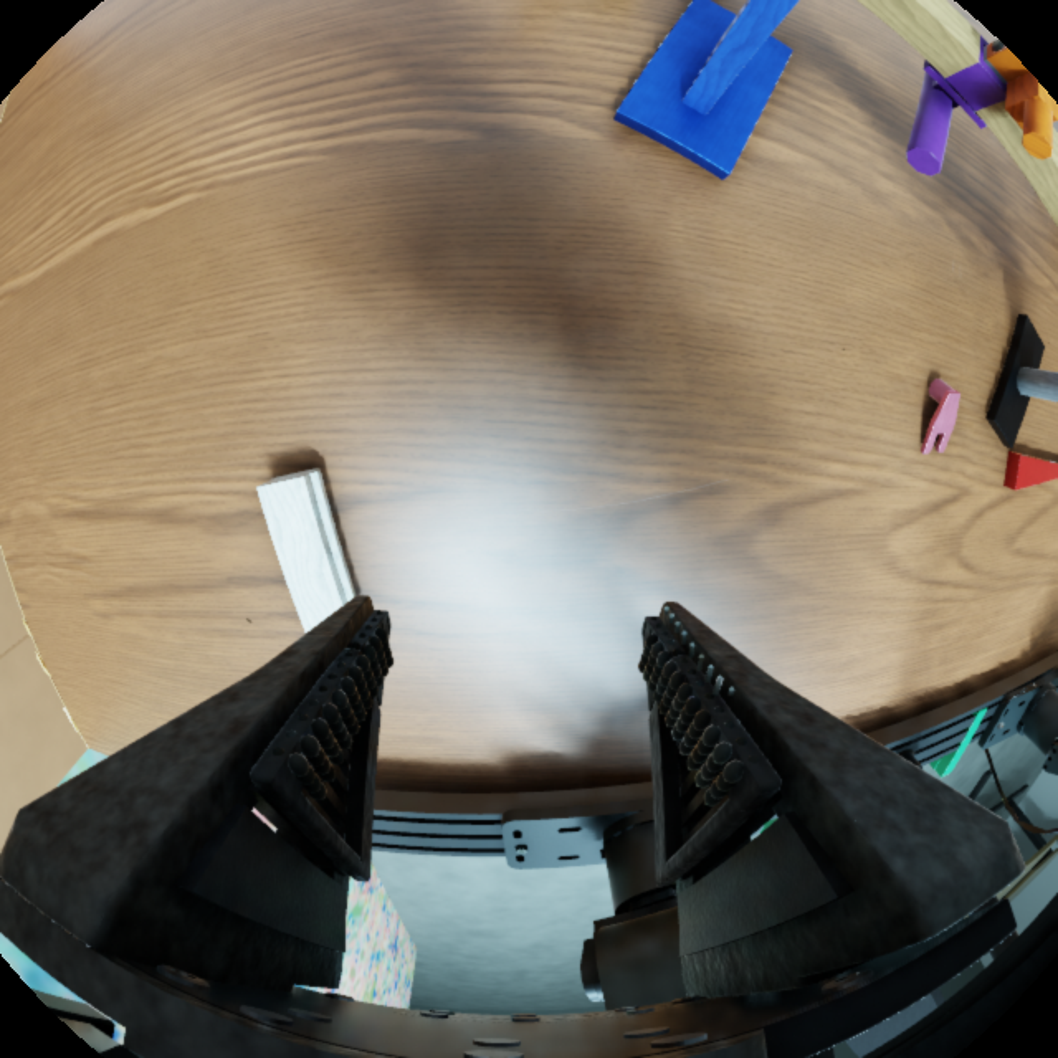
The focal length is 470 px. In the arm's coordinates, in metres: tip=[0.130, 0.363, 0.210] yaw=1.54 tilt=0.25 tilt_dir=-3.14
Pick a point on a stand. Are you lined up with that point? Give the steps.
Stand: at (1017, 395)
Going straight down, the gripper lands at: (520, 470)
Offset right in the picture ≈ 0.361 m
Offset up in the picture ≈ 0.090 m
Picture right, in the arm's axes = (cos(yaw), sin(yaw)) = (cos(1.54), sin(1.54)) = (0.031, 1.000)
Picture up, in the arm's axes = (-sin(yaw), cos(yaw)) = (-1.000, 0.031)
Move = offset right × picture right + offset up × picture up = 0.361 × (0.031, 1.000) + 0.090 × (-1.000, 0.031) = (-0.079, 0.364) m
New position = tip + move = (0.130, 0.363) + (-0.079, 0.364) = (0.051, 0.727) m
Distance to move = √((-0.079)² + 0.364²) = 0.372 m
Lined up (within 0.02 m)? 0.372 ≥ 0.02, so no
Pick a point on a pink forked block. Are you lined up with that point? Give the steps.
Pink forked block: at (948, 420)
Going straight down, the gripper lands at: (520, 470)
Offset right in the picture ≈ 0.267 m
Offset up in the picture ≈ 0.055 m
Picture right, in the arm's axes = (cos(yaw), sin(yaw)) = (cos(1.54), sin(1.54)) = (0.031, 1.000)
Picture up, in the arm's axes = (-sin(yaw), cos(yaw)) = (-1.000, 0.031)
Move = offset right × picture right + offset up × picture up = 0.267 × (0.031, 1.000) + 0.055 × (-1.000, 0.031) = (-0.047, 0.269) m
New position = tip + move = (0.130, 0.363) + (-0.047, 0.269) = (0.083, 0.632) m
Distance to move = √((-0.047)² + 0.269²) = 0.273 m
Lined up (within 0.02 m)? 0.273 ≥ 0.02, so no
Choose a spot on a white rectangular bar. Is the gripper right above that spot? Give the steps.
White rectangular bar: at (313, 589)
Going straight down, the gripper lands at: (520, 470)
Offset right in the picture ≈ -0.109 m
Offset up in the picture ≈ -0.061 m
Picture right, in the arm's axes = (cos(yaw), sin(yaw)) = (cos(1.54), sin(1.54)) = (0.031, 1.000)
Picture up, in the arm's axes = (-sin(yaw), cos(yaw)) = (-1.000, 0.031)
Move = offset right × picture right + offset up × picture up = -0.109 × (0.031, 1.000) + (-0.061) × (-1.000, 0.031) = (0.058, -0.111) m
New position = tip + move = (0.130, 0.363) + (0.058, -0.111) = (0.188, 0.252) m
Distance to move = √(0.058² + (-0.111)²) = 0.125 m
Lined up (within 0.02 m)? 0.125 ≥ 0.02, so no
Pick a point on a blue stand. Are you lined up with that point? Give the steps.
Blue stand: at (701, 83)
Going straight down, the gripper lands at: (520, 470)
Offset right in the picture ≈ 0.076 m
Offset up in the picture ≈ 0.202 m
Picture right, in the arm's axes = (cos(yaw), sin(yaw)) = (cos(1.54), sin(1.54)) = (0.031, 1.000)
Picture up, in the arm's axes = (-sin(yaw), cos(yaw)) = (-1.000, 0.031)
Move = offset right × picture right + offset up × picture up = 0.076 × (0.031, 1.000) + 0.202 × (-1.000, 0.031) = (-0.200, 0.082) m
New position = tip + move = (0.130, 0.363) + (-0.200, 0.082) = (-0.070, 0.445) m
Distance to move = √((-0.200)² + 0.082²) = 0.216 m
Lined up (within 0.02 m)? 0.216 ≥ 0.02, so no
